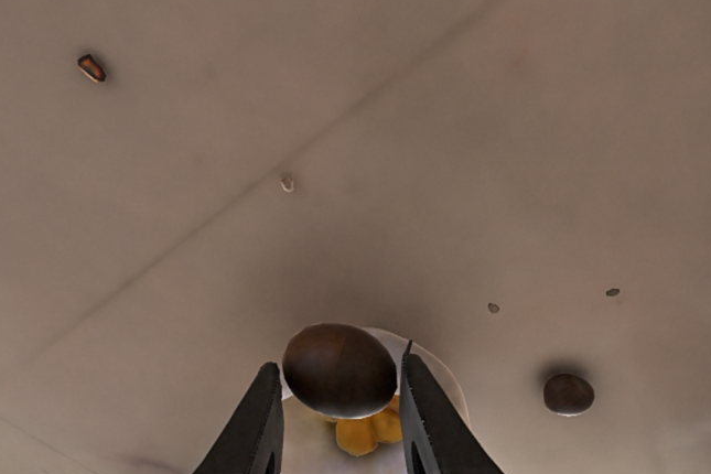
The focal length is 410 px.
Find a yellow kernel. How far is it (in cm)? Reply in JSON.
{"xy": [348, 440], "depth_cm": 24.9}
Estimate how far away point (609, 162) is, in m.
0.175
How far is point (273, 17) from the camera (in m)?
0.161
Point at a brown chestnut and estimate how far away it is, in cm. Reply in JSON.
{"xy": [361, 373], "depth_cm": 9.3}
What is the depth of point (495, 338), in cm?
24.1
